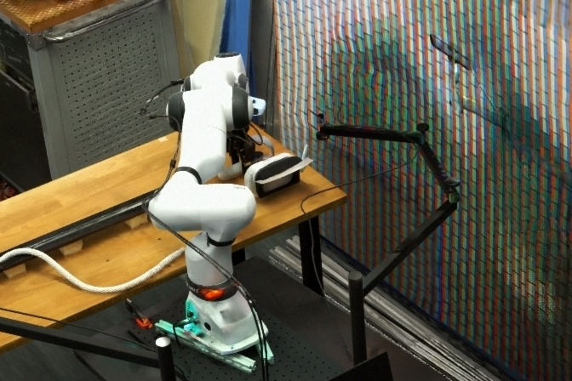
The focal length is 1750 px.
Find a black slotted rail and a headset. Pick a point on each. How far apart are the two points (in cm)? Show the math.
Black slotted rail: pixel (13, 268), depth ≈ 467.8 cm
Headset: pixel (267, 175), depth ≈ 480.5 cm
Gap in the image plane ≈ 72.7 cm
Depth gap = 480.5 − 467.8 = 12.7 cm
Distance = √(gap in the image plane² + depth gap²) = √(72.7² + 12.7²) = 73.8 cm
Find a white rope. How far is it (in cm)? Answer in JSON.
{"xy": [88, 289], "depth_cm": 460.2}
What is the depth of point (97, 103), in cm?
567.9
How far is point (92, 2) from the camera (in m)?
5.476
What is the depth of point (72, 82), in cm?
558.3
